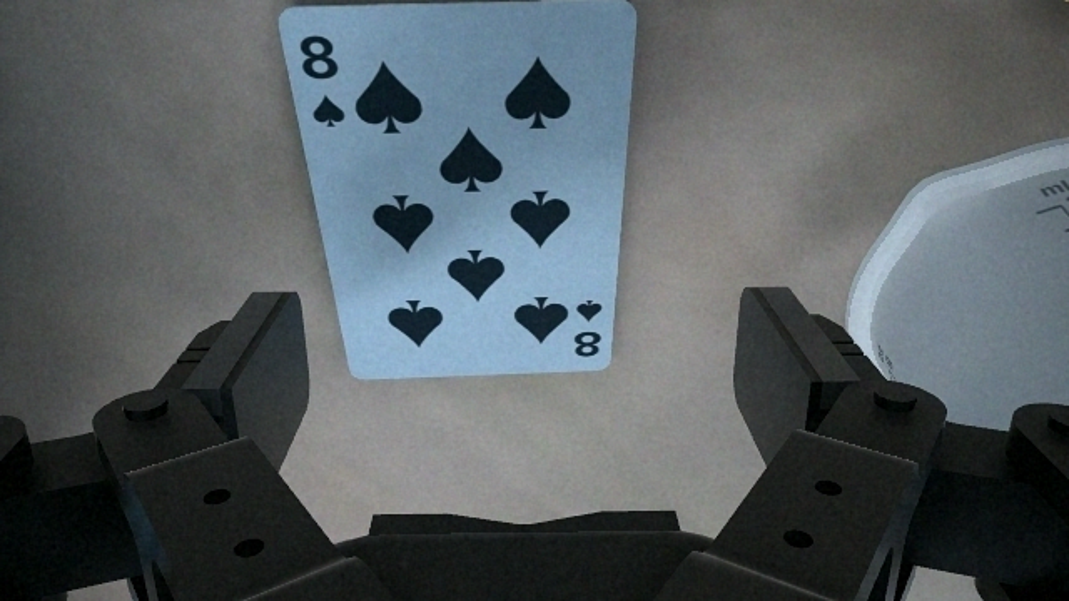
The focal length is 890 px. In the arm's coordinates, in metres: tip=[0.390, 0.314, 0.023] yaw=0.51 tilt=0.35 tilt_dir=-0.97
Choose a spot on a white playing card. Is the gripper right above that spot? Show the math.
White playing card: pixel (526, 102)
Spot straight below the gripper: (516, 245)
Error right in the picture ≈ 0.001 m
Error up in the picture ≈ 0.031 m
Picture right, in the arm's axes = (cos(yaw), sin(yaw)) = (cos(0.51), sin(0.51)) = (0.873, 0.488)
Picture up, in the arm's axes = (-sin(yaw), cos(yaw)) = (-0.488, 0.873)
Move = error right × picture right + error up × picture up = 0.001 × (0.873, 0.488) + 0.031 × (-0.488, 0.873) = (-0.014, 0.028) m
Goal = tip + move = (0.390, 0.314) + (-0.014, 0.028) = (0.376, 0.342) m
Length of the move = √((-0.014)² + 0.028²) = 0.031 m
Lined up (within 0.02 m)? 0.031 ≥ 0.02, so no
